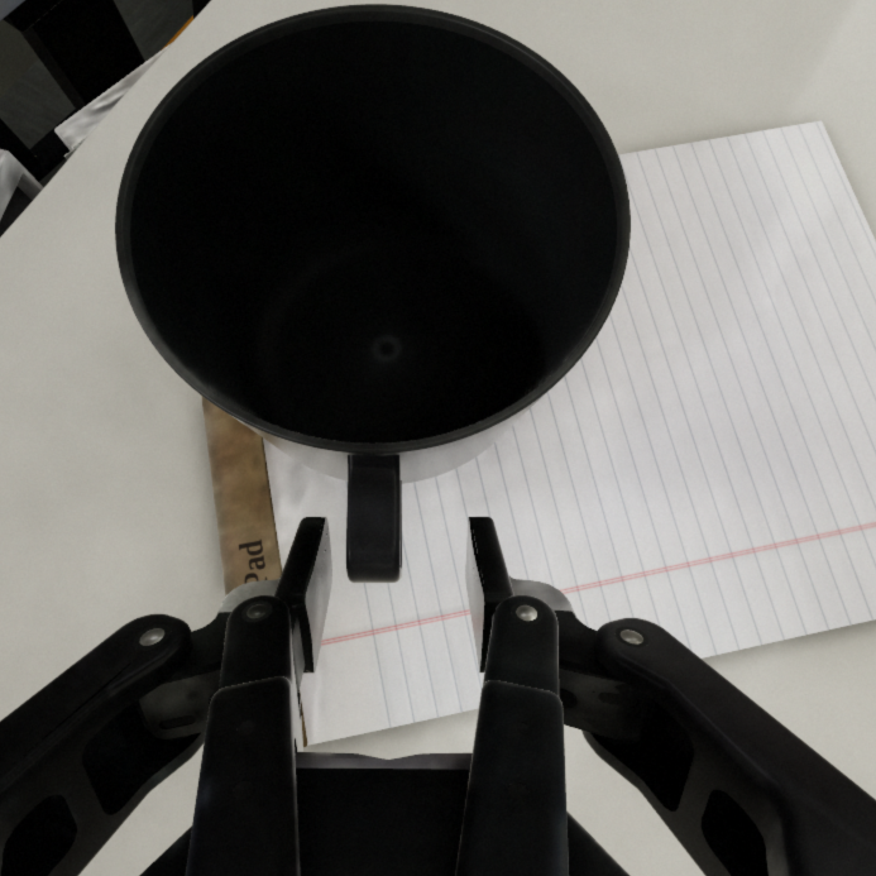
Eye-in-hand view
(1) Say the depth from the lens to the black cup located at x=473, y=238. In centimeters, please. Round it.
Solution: About 21 cm.
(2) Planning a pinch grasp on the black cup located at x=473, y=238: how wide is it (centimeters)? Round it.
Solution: About 14 cm.
